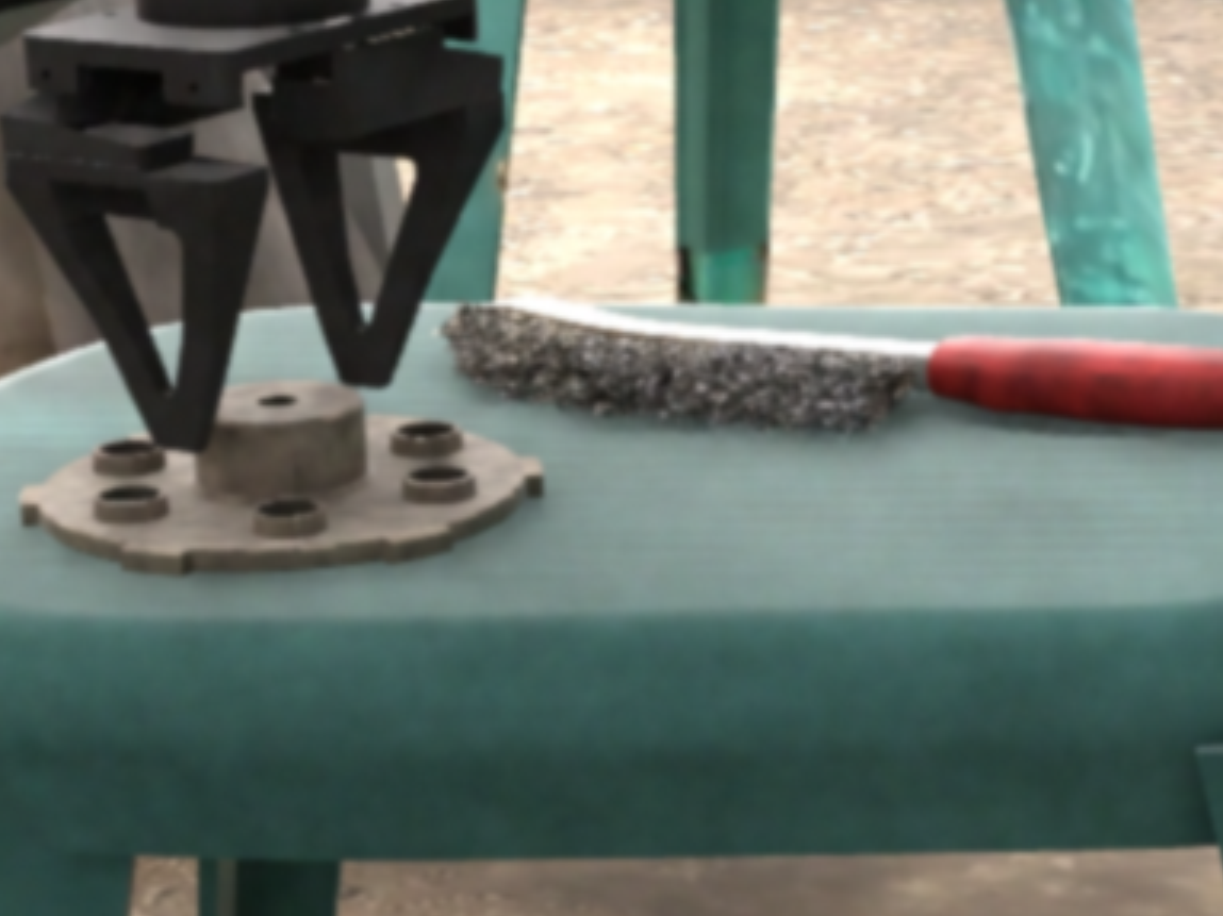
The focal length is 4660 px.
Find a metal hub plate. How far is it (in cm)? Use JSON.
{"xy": [301, 448], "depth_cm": 113.1}
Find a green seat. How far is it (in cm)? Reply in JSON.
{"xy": [994, 713], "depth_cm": 103.1}
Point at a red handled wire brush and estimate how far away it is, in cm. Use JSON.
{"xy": [646, 362], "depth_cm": 121.3}
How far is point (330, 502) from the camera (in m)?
1.134
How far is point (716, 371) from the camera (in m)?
1.212
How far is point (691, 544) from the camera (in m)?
1.107
